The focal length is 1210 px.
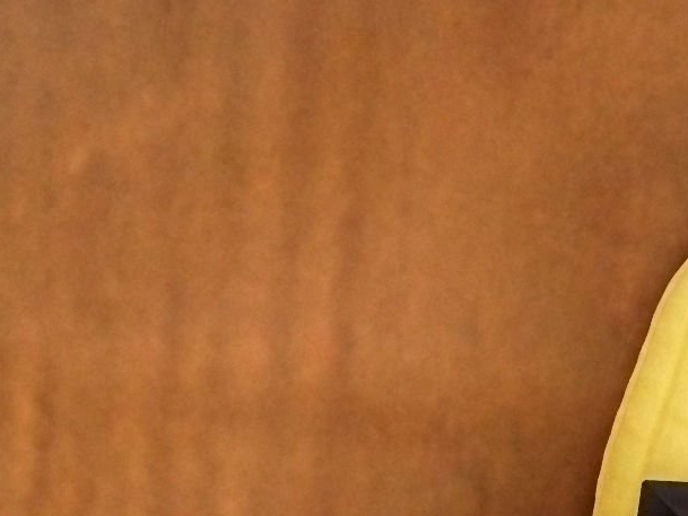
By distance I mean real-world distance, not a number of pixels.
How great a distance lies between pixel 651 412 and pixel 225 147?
52 millimetres

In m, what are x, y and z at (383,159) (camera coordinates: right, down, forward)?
(0.004, -0.011, 0.133)

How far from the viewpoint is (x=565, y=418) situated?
0.14m

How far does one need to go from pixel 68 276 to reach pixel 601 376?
61 mm

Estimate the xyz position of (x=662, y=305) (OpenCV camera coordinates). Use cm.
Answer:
(3.1, 0.5, 12.1)

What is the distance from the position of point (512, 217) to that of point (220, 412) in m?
0.04

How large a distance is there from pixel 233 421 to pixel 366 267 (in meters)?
0.02

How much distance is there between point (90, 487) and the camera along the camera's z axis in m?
0.14

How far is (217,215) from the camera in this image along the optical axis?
13.4cm

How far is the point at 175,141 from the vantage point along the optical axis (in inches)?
5.19

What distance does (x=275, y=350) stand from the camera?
0.449 feet

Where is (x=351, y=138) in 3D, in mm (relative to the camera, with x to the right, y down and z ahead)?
(1, -13, 132)

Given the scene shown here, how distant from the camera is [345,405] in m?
0.14

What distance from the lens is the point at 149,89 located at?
13.1 centimetres

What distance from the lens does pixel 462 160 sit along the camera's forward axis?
0.13m

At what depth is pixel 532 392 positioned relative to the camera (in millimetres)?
139

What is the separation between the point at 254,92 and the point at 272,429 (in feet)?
0.13
